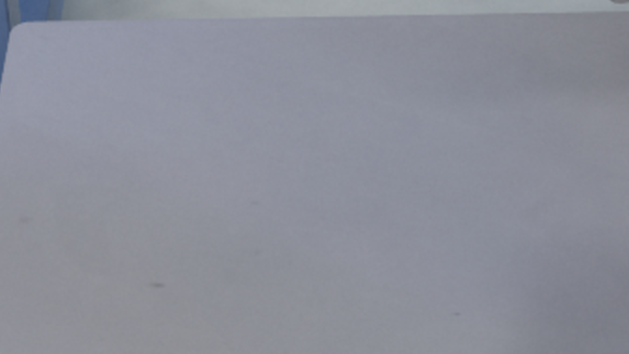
distance camera point column 307, row 265
Round it. Spell it out.
two hundred twelve centimetres
Point column 534, row 30: more than 600 centimetres from the lens or not?
no
What's the camera depth reading for point column 185, row 81? Round it. Spell it out.
two hundred twenty-seven centimetres
Distance of point column 616, row 345 from the lens? Round it. Spell it out.
two hundred five centimetres
In this picture, how far from the camera is point column 6, row 205? Round it. Spell it out.
two hundred eighteen centimetres
